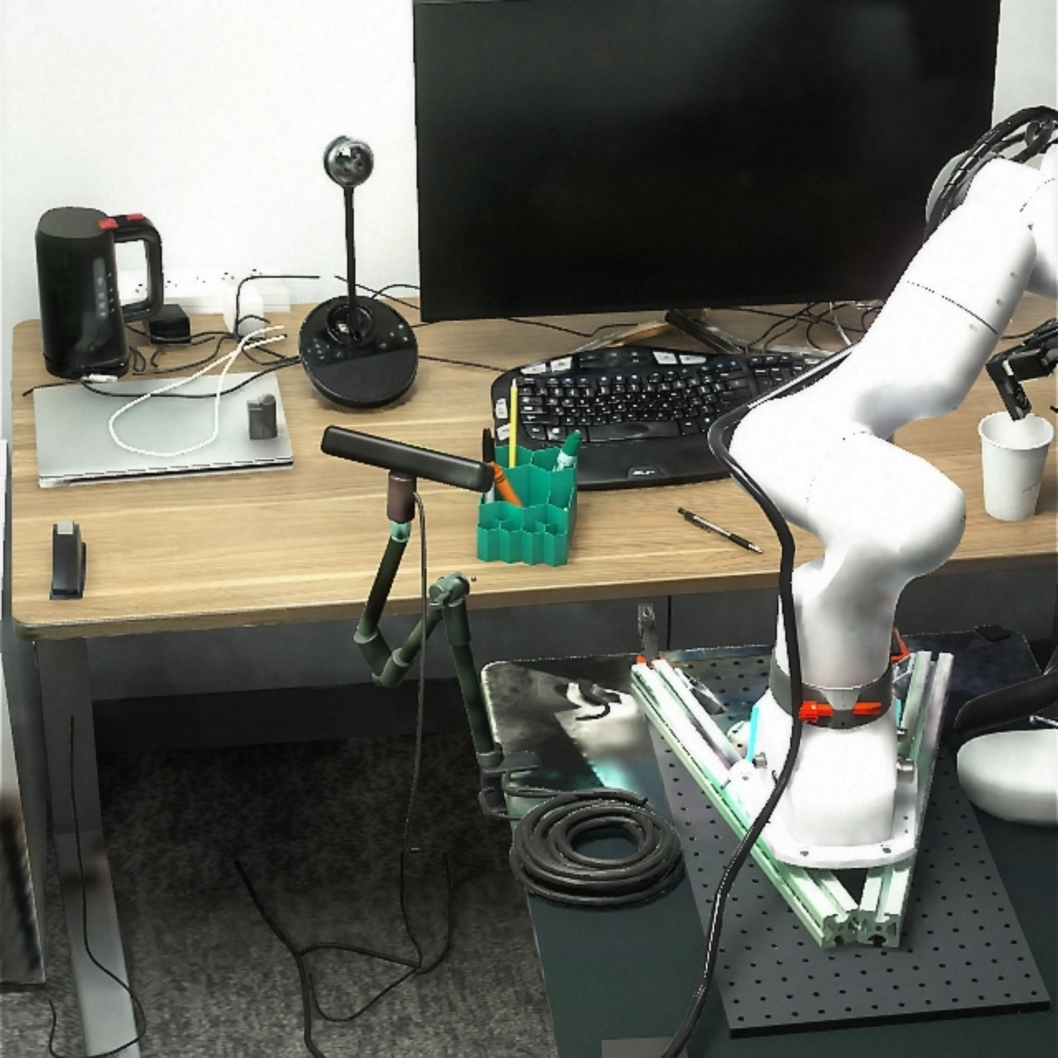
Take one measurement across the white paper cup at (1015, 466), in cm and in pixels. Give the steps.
Actual size ≈ 7.0 cm
Opposite edges: (984, 466), (1044, 466)
Size in pixels = 1044 − 984 = 60 px
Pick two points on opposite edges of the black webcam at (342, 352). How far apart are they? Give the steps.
Actual size ≈ 15.1 cm
Opposite edges: (299, 352), (418, 352)
Size in pixels = 418 − 299 = 119 px
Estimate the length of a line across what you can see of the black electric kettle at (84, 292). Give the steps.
Actual size ≈ 16.0 cm
Opposite edges: (38, 294), (163, 289)
Size in pixels = √((163 − 38)² + (294 − 289)²) = 125 px
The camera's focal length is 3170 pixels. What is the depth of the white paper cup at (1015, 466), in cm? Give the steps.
Distance = focal length × actual size / size in pixels = 3170 × 7.0 / 60 = 369.8 cm
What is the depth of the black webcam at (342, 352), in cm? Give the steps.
Distance = focal length × actual size / size in pixels = 3170 × 15.1 / 119 = 402.2 cm
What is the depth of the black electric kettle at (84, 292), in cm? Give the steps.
Distance = focal length × actual size / size in pixels = 3170 × 16.0 / 125 = 405.8 cm
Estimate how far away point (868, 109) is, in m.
3.878
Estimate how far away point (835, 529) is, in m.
2.943
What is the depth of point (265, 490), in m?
3.786
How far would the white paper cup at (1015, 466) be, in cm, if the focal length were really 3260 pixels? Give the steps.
Distance = focal length × actual size / size in pixels = 3260 × 7.0 / 60 = 380.3 cm
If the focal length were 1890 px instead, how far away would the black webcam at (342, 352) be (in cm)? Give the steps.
Distance = focal length × actual size / size in pixels = 1890 × 15.1 / 119 = 239.8 cm
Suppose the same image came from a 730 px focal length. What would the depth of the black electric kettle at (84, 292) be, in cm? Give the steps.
Distance = focal length × actual size / size in pixels = 730 × 16.0 / 125 = 93.4 cm
